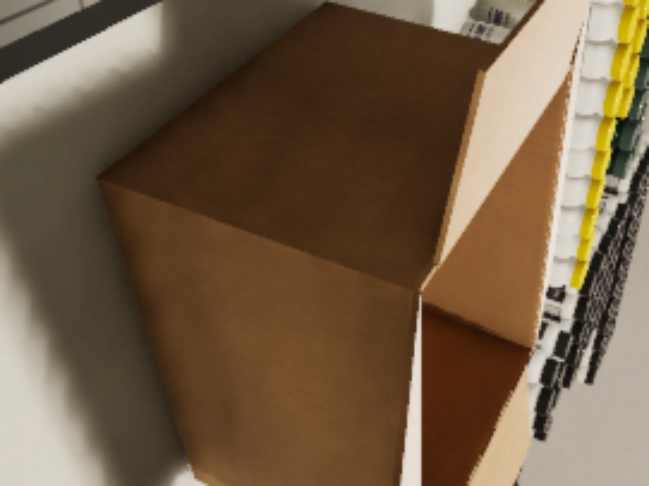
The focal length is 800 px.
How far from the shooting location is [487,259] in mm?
531

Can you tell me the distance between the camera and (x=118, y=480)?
1.489ft

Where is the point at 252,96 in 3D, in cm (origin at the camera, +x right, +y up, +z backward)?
(-3.3, 7.2, -39.9)

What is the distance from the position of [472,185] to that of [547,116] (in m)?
0.160

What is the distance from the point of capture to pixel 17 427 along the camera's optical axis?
0.376 meters

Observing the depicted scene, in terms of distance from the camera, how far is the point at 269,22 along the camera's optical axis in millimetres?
430

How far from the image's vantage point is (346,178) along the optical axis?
34.8 cm

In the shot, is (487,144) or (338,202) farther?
(338,202)

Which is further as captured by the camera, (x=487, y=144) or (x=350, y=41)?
(x=350, y=41)

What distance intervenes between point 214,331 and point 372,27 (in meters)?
0.185

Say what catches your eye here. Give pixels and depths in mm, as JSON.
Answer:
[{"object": "brown cardboard box", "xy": [298, 396], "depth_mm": 391}]

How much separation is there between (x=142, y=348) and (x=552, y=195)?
0.790 ft

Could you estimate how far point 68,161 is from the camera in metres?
0.346

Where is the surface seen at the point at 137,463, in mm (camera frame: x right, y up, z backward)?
(-96, -115, -464)

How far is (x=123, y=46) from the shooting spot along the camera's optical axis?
349 millimetres

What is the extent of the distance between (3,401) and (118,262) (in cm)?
7.3

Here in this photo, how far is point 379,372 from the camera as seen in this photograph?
343 mm

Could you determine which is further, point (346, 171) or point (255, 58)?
point (255, 58)
